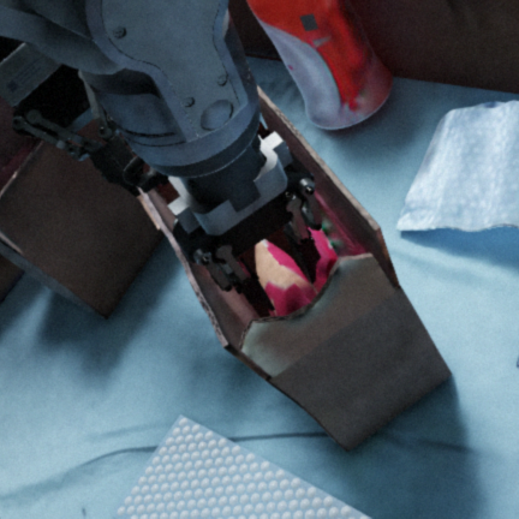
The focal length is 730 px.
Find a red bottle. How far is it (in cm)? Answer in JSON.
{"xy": [340, 77], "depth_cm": 71.6}
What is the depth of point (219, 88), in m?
0.307
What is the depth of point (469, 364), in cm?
57.4
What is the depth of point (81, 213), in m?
0.717
